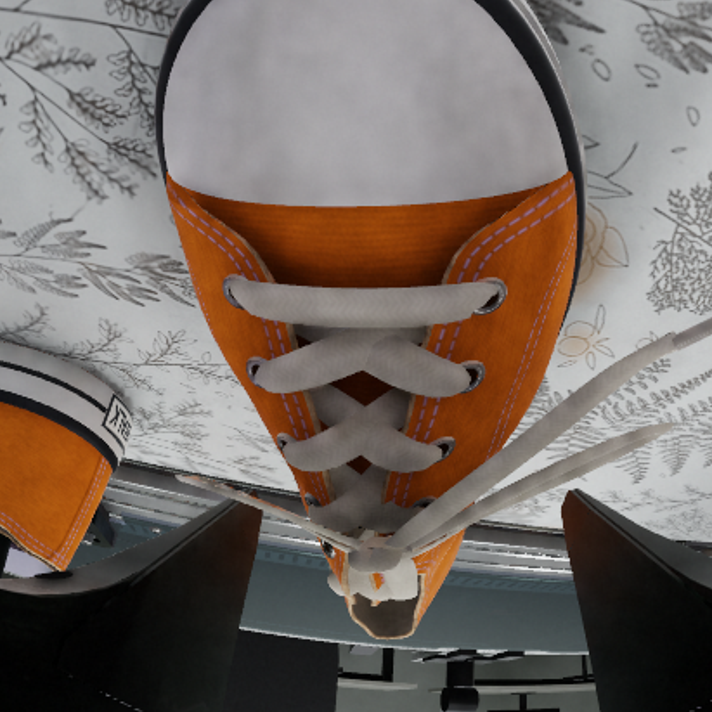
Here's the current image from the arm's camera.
farther from viewpoint point column 458, row 56 vs the orange shoe near column 378, row 258: the orange shoe near column 378, row 258
distance point column 125, row 165 to the orange shoe near column 378, row 258: 8.0 centimetres
depth of point column 125, row 165: 12.6 centimetres
point column 383, row 603 observed depth: 22.5 centimetres
estimated depth of point column 442, row 0: 6.1 centimetres
